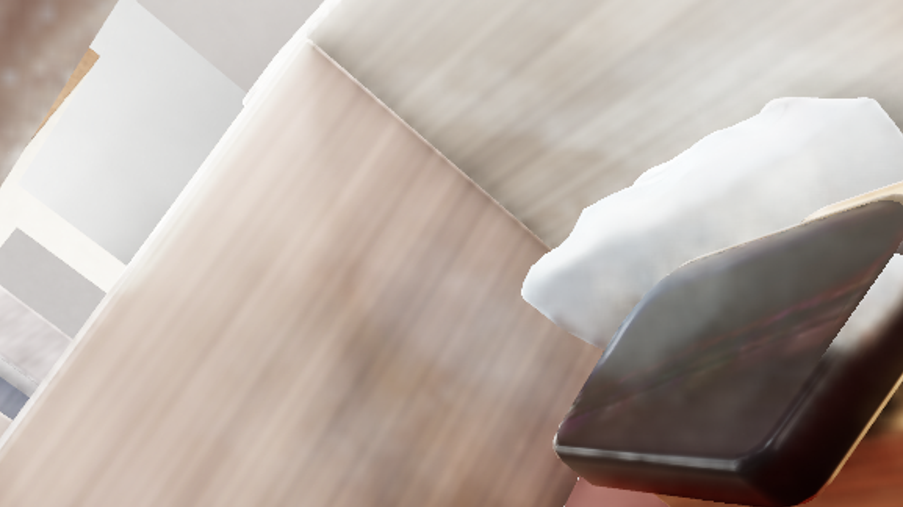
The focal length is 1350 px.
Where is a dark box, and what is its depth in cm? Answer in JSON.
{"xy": [767, 327], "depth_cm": 18.9}
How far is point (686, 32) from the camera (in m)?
0.248
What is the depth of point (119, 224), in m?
0.466
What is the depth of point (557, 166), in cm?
29.3
